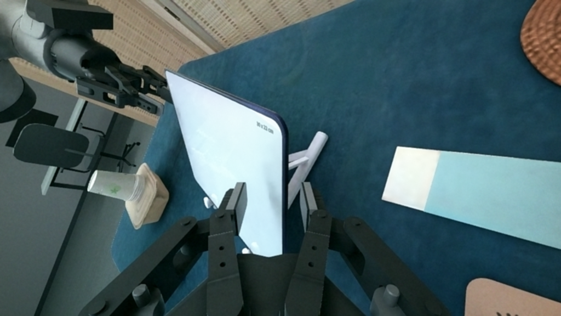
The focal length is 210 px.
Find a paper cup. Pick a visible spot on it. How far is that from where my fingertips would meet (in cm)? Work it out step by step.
Where the fingertips would meet: pixel (273, 195), depth ≈ 16.4 cm
Paper cup: pixel (110, 186), depth ≈ 48.6 cm
Ahead = object depth - fingertip depth = 48.6 - 16.4 = 32.2 cm
Right of the fingertips ≈ -39.8 cm
Down from the fingertips ≈ 3.7 cm
Distance = sqrt(ahead^2 + right^2 + down^2) = sqrt(32.2^2 + (-39.8)^2 + 3.7^2) = 51.3 cm
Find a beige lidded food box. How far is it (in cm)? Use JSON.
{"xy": [160, 199], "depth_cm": 51.9}
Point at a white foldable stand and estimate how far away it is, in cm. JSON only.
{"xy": [303, 168], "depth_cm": 29.5}
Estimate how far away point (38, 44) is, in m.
0.294
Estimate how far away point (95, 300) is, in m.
0.078
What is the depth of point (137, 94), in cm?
31.7
